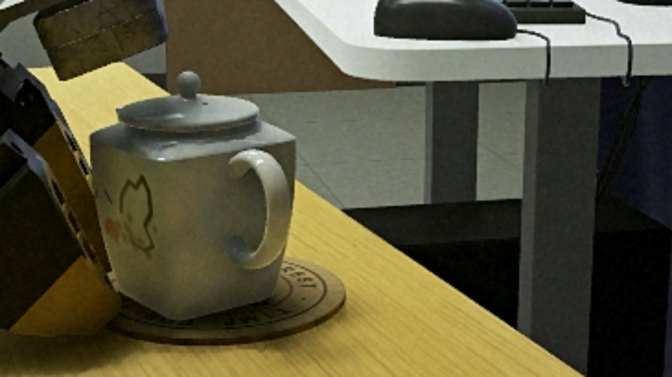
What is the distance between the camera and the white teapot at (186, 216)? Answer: Approx. 0.5 m
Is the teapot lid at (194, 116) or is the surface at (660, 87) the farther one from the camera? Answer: The surface at (660, 87)
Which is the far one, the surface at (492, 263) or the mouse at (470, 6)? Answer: The surface at (492, 263)
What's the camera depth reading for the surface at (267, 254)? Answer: Approx. 0.4 m
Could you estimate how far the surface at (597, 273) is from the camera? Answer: Approx. 1.7 m
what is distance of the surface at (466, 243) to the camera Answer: Approx. 1.7 m
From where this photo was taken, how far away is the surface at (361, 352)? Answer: Approx. 0.5 m
